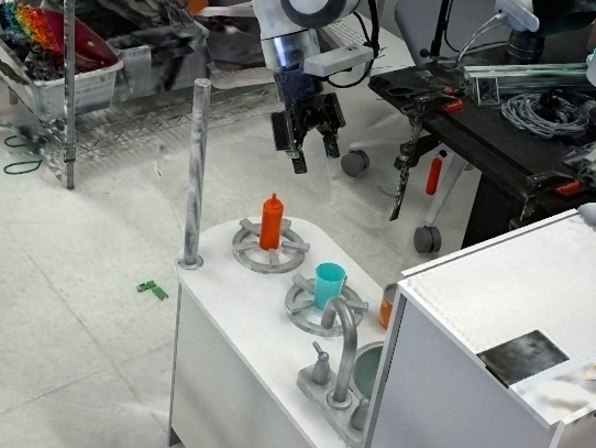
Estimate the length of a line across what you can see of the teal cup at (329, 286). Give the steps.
Real size ≈ 4.4 cm
Endpoints: (314, 285), (341, 287)
Apparent size = √((341 - 314)² + (287 - 285)²) = 27 px
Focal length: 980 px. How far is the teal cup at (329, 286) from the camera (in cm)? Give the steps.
Depth = focal length · real size / apparent size = 980 · 4.4 / 27 = 159.7 cm
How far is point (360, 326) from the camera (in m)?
1.600
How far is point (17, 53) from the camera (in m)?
2.686
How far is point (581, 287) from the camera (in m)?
1.127
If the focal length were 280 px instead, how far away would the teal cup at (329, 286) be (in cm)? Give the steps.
Depth = focal length · real size / apparent size = 280 · 4.4 / 27 = 45.6 cm
